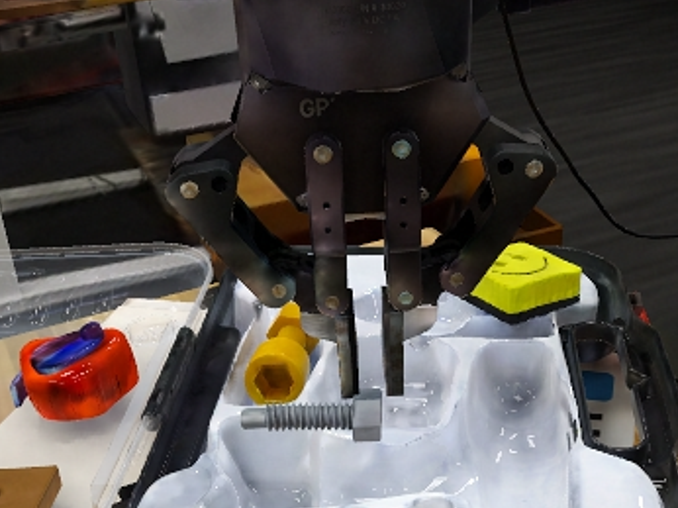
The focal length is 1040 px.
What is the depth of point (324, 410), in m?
0.387
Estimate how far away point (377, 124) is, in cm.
33.4
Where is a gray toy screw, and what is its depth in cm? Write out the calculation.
Location: (365, 406)
Edges: (241, 415), (382, 415)
Size in pixels = 382 − 241 = 141 px
Real size ≈ 5.3 cm
Distance from the camera = focal length × real size / size in pixels = 1040 × 5.3 / 141 = 39.1 cm
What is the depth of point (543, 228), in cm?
217.7
